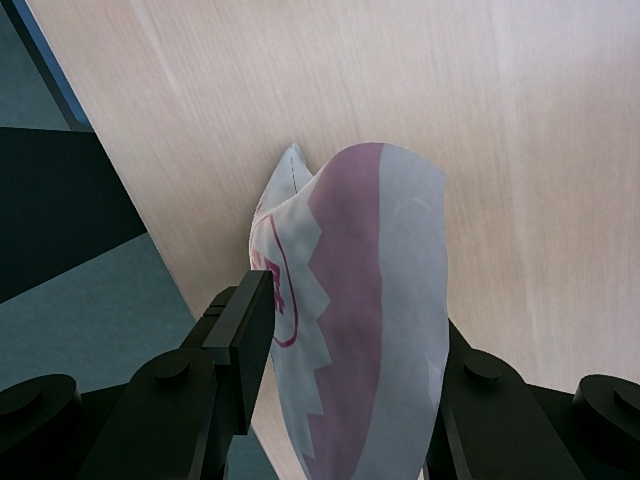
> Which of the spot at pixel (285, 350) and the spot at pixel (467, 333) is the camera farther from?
the spot at pixel (467, 333)
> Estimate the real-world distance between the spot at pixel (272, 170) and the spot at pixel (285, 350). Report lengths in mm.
116 mm
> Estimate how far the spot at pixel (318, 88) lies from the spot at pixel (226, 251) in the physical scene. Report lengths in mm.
120 mm
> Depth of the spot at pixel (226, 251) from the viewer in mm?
196 mm
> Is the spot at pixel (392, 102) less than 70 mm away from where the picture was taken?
no
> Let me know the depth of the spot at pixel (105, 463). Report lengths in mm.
32 mm
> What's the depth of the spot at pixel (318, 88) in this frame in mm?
164 mm
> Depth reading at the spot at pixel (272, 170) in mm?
179 mm
